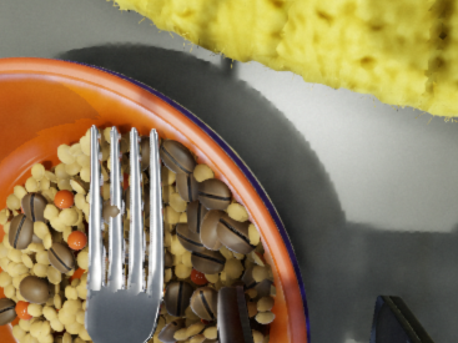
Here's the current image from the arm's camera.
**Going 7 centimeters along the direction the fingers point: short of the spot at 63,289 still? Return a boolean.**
false

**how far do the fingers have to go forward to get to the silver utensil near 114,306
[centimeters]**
2.5

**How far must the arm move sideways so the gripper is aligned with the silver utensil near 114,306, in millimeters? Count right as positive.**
-54

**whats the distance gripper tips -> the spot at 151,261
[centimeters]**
5.0

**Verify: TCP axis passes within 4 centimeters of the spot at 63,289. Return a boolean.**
false

